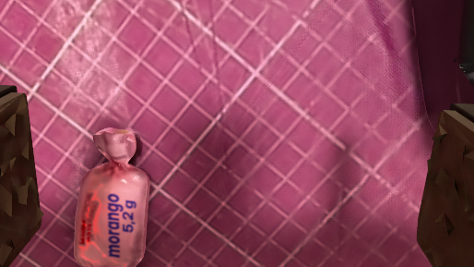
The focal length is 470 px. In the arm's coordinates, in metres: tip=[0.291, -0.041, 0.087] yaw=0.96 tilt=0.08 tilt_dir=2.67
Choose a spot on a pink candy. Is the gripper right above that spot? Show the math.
Pink candy: pixel (98, 227)
Spot straight below the gripper: (240, 98)
Gap right in the image ≈ -0.043 m
Gap up in the image ≈ -0.040 m
Image right, in the arm's axes = (cos(yaw), sin(yaw)) = (cos(0.96), sin(0.96)) = (0.574, 0.819)
Image up, in the arm's axes = (-sin(yaw), cos(yaw)) = (-0.819, 0.574)
Move = gap right * image right + gap up * image up = -0.043 * (0.574, 0.819) + (-0.040) * (-0.819, 0.574) = (0.008, -0.058) m
Target = tip + move = (0.291, -0.041) + (0.008, -0.058) = (0.299, -0.099) m
Length of the move = sqrt(0.008^2 + (-0.058)^2) = 0.059 m
Lined up (within 0.02 m)? 0.059 >= 0.02, so no
